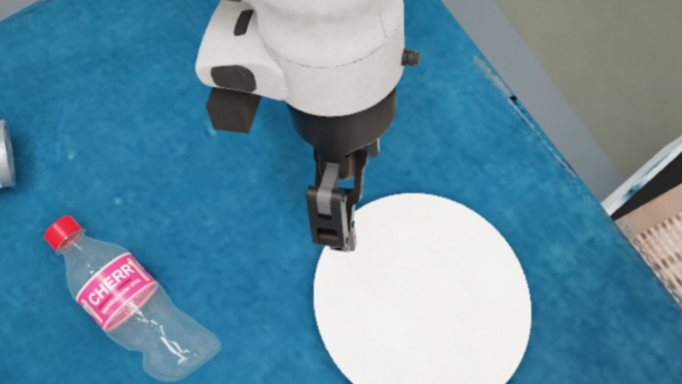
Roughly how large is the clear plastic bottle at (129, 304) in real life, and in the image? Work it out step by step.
Real span: about 15.6 cm
Edge pixels: (63, 240), (196, 369)
Apparent span = sqrt((196 - 63)^2 + (369 - 240)^2) = 185 px
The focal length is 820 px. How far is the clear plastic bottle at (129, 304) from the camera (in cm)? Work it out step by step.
Depth = focal length * real span / apparent span = 820 * 15.6 / 185 = 69.1 cm
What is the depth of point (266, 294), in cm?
75.2
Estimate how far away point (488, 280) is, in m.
0.784
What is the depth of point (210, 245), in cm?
75.6
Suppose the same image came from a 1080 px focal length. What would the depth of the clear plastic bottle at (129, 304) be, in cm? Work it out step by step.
Depth = focal length * real span / apparent span = 1080 * 15.6 / 185 = 91.1 cm
